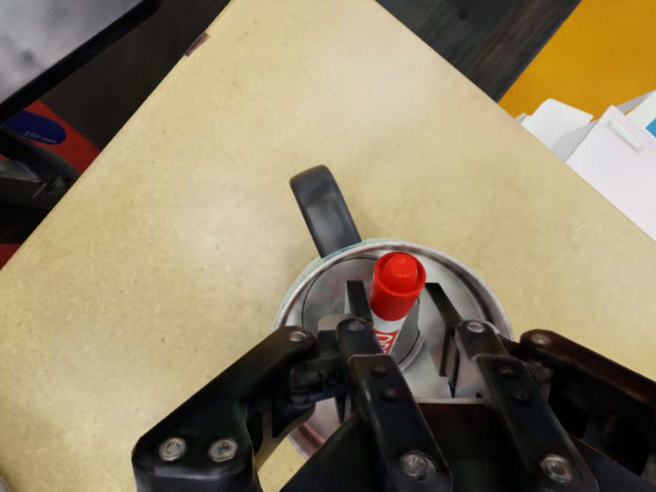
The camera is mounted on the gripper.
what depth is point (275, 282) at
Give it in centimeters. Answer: 24.9
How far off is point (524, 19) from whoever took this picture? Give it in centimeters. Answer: 98.5
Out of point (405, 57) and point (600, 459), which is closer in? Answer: point (600, 459)
